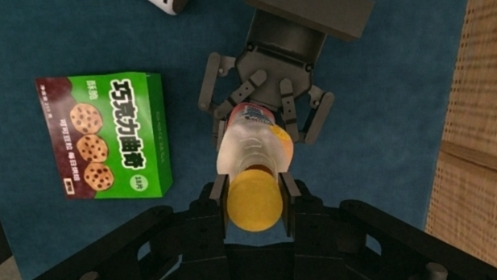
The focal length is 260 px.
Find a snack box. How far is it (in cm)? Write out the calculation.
Location: (122, 133)
Edges: (97, 75), (111, 197)
Span in the image = √((111 − 97)² + (197 − 75)²) = 123 px
True span ≈ 16.0 cm
Depth = focal length × true span / span in the image = 260 × 16.0 / 123 = 33.8 cm
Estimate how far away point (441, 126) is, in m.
0.380
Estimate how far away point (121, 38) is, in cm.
34.9
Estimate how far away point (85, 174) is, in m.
0.350
